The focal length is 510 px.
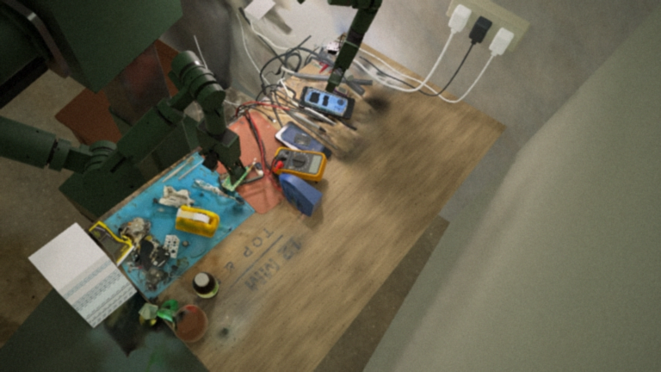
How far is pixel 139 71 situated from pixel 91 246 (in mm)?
445

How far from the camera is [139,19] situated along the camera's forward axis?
1.12 meters

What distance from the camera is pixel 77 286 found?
1.16 m

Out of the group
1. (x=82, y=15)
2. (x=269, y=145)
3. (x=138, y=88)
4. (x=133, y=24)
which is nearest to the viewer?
(x=82, y=15)

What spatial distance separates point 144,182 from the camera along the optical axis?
195.8 centimetres

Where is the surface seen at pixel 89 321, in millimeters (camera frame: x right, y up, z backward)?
(-571, -322, -1200)

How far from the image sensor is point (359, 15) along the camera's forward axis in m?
1.19

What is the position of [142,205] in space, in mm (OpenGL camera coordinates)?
(-503, -52, -1353)

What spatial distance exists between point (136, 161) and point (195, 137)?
1061mm

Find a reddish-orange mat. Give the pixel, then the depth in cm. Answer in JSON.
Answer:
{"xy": [261, 189], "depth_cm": 140.9}

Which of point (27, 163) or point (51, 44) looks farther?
point (27, 163)

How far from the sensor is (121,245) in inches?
50.41

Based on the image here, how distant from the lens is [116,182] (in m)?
1.05

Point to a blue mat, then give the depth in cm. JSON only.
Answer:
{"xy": [163, 225], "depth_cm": 133.6}

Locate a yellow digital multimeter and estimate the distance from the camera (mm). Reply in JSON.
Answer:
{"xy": [306, 160], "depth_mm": 1391}

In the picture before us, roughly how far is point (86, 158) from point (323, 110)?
0.69 m

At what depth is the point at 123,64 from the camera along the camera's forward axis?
116.1 centimetres

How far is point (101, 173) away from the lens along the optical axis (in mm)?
1033

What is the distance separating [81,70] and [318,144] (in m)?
0.65

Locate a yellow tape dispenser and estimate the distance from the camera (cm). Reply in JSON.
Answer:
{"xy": [203, 220], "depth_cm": 129.2}

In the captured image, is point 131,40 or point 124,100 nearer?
point 131,40
